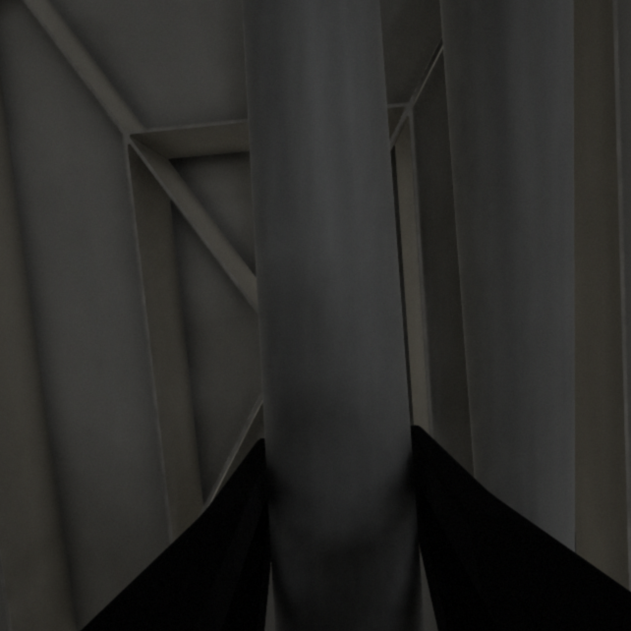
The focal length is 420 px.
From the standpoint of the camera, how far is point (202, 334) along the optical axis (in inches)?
8.09

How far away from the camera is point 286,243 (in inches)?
3.29

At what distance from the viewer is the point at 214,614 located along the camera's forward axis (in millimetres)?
61

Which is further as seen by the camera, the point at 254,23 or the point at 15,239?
the point at 15,239

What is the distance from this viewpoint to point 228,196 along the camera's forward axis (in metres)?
0.197

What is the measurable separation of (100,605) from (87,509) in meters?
0.053

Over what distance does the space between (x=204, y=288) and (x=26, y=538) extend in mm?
140

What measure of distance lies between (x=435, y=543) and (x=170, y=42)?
0.729ft

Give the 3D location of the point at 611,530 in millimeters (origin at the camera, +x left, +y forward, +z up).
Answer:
(-125, 178, -90)

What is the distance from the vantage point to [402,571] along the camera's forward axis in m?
0.091

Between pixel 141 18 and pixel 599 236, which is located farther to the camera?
pixel 141 18

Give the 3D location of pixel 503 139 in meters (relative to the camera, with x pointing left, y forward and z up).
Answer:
(-0.055, 0.118, 0.051)

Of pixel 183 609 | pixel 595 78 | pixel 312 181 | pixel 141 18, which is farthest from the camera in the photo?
pixel 141 18

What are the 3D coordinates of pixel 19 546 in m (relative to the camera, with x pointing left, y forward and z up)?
(0.134, 0.194, -0.104)

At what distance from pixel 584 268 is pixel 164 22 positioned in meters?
0.220

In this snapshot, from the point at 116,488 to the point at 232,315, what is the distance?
108 millimetres

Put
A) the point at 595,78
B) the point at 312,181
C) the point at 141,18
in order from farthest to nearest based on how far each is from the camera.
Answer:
the point at 141,18
the point at 595,78
the point at 312,181

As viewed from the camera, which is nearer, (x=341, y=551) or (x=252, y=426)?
(x=341, y=551)

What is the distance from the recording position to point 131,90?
193 millimetres

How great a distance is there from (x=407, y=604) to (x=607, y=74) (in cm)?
18.6

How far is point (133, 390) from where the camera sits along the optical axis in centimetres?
21.1

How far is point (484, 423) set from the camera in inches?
5.52

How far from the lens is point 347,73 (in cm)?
8.0
